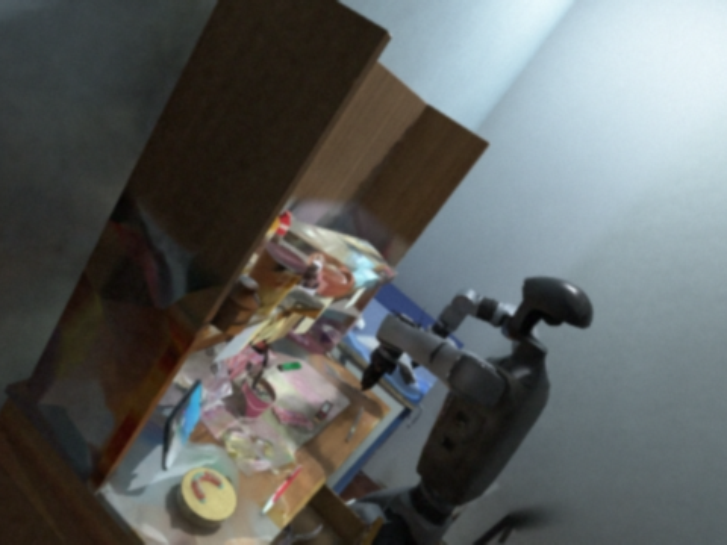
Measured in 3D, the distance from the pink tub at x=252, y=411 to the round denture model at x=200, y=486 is 10.0 in.
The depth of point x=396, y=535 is 45.0 in.
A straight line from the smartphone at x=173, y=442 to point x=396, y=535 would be 22.3 in long.
